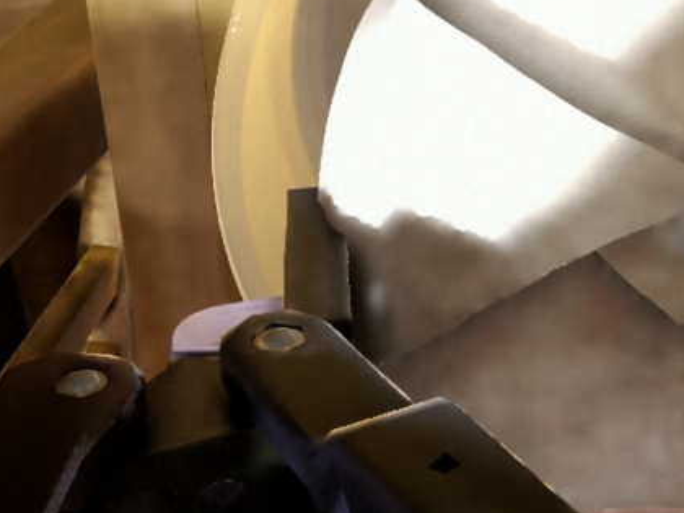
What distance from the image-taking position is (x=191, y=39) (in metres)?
0.272

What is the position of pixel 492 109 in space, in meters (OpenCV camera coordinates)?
(0.015, -0.015, 0.131)

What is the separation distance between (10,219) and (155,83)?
0.082m

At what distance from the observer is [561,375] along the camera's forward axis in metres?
0.161

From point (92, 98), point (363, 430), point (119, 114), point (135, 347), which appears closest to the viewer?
point (363, 430)

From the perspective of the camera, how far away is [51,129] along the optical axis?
362mm

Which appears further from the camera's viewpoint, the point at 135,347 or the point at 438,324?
the point at 135,347

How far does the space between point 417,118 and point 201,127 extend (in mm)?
149

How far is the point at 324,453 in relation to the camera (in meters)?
0.102

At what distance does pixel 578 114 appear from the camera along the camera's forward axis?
0.126 m

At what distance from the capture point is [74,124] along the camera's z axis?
37.7cm

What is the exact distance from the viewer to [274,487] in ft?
0.401

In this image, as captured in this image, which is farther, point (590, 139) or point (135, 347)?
point (135, 347)

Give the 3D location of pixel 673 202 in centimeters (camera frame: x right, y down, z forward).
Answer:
(3.2, -0.5, 12.4)

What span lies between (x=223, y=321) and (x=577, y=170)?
41 mm

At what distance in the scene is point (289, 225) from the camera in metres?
0.151

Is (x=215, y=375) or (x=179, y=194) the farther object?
(x=179, y=194)

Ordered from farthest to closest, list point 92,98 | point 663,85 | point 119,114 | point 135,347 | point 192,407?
point 135,347 > point 92,98 > point 119,114 > point 663,85 > point 192,407

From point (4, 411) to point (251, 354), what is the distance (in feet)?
0.075

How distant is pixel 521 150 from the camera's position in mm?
129

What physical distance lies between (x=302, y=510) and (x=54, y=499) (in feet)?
0.101

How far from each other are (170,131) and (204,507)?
0.168 meters

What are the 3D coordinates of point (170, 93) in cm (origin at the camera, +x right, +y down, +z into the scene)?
(-3.7, -3.5, 27.7)
